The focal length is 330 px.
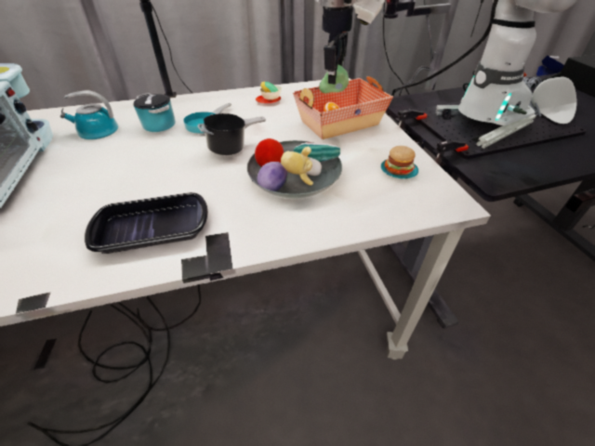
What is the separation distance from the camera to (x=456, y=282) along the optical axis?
5.120ft

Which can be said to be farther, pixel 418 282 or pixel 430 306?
pixel 430 306

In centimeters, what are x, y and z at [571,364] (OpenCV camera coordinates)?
(106.9, 55.4, 128.0)

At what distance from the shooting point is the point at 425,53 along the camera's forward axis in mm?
1978

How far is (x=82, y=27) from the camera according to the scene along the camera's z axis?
147.5cm

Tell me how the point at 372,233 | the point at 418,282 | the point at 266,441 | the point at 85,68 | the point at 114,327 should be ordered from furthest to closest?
the point at 85,68 > the point at 114,327 > the point at 266,441 > the point at 418,282 > the point at 372,233

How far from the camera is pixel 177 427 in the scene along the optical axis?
3.671 feet

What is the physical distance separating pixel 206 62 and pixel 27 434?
172.4 cm

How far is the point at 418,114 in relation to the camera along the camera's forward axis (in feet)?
3.54

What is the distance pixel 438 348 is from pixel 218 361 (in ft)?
2.88

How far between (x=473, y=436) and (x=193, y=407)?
3.169ft

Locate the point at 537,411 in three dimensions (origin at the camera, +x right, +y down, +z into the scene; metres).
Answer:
(0.851, 0.667, 1.161)

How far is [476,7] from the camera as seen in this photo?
1843mm

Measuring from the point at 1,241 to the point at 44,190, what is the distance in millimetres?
180

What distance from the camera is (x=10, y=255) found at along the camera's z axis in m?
0.69

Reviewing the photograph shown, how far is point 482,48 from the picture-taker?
2034 millimetres

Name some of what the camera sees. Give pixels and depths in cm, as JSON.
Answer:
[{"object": "black tray", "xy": [142, 219], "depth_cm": 76.0}, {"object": "teal toy pot", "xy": [156, 119], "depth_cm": 102.3}, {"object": "yellow plush toy", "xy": [304, 169], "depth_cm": 83.1}, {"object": "teal toy kettle", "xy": [97, 123], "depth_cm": 100.7}, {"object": "orange checkered box", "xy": [372, 106], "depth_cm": 100.9}, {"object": "toy hamburger", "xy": [399, 151], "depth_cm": 85.0}]

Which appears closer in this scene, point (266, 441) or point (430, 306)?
point (266, 441)
